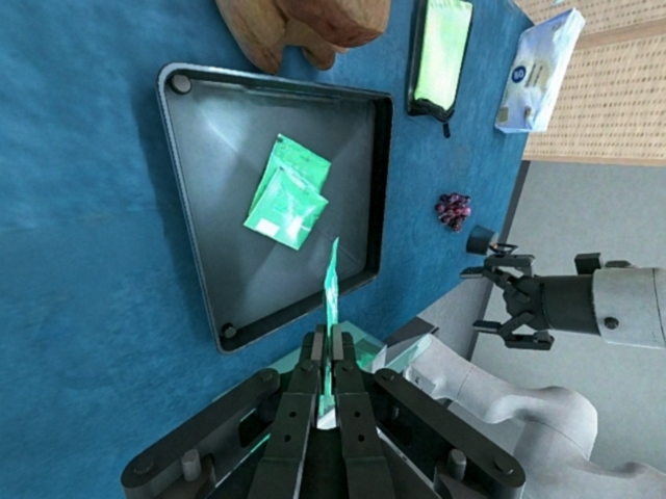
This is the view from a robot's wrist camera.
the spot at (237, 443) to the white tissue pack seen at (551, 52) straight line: 84.6 cm.
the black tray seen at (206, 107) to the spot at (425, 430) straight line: 27.3 cm.
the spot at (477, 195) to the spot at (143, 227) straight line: 75.5 cm.
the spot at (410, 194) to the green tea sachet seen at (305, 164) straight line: 25.8 cm.
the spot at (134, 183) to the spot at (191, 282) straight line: 10.7 cm.
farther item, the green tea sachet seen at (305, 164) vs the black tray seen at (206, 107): The green tea sachet.
